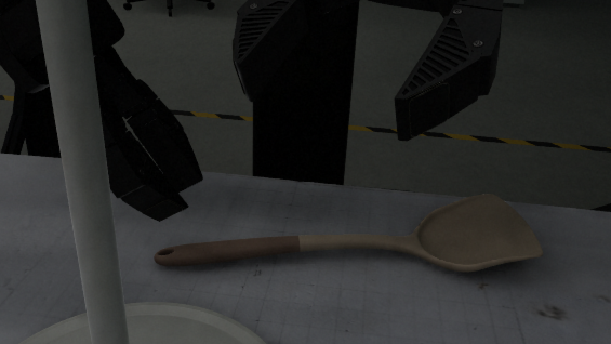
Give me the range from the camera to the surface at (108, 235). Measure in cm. 26.8 cm
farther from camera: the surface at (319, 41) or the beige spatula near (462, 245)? the surface at (319, 41)
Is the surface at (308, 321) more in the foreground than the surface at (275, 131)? yes
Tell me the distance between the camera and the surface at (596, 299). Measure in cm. 46.9 cm
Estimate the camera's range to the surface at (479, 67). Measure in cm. 26.3 cm
